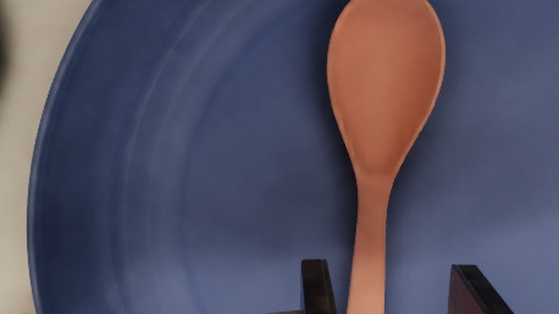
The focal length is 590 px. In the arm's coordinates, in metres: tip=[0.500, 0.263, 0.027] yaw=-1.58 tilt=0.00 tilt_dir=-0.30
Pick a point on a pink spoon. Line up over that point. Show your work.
Pink spoon: pixel (383, 22)
Spot straight below the gripper: (378, 257)
Error right in the image ≈ -0.003 m
Error up in the image ≈ 0.073 m
Image right, in the arm's axes = (cos(yaw), sin(yaw)) = (cos(-1.58), sin(-1.58)) = (-0.009, -1.000)
Image up, in the arm's axes = (-sin(yaw), cos(yaw)) = (1.000, -0.009)
Move = error right × image right + error up × image up = -0.003 × (-0.009, -1.000) + 0.073 × (1.000, -0.009) = (0.073, 0.002) m
Goal = tip + move = (0.500, 0.263) + (0.073, 0.002) = (0.573, 0.265) m
Length of the move = √(0.073² + 0.002²) = 0.073 m
Lined up already (within 0.02 m)? 0.073 ≥ 0.02, so no
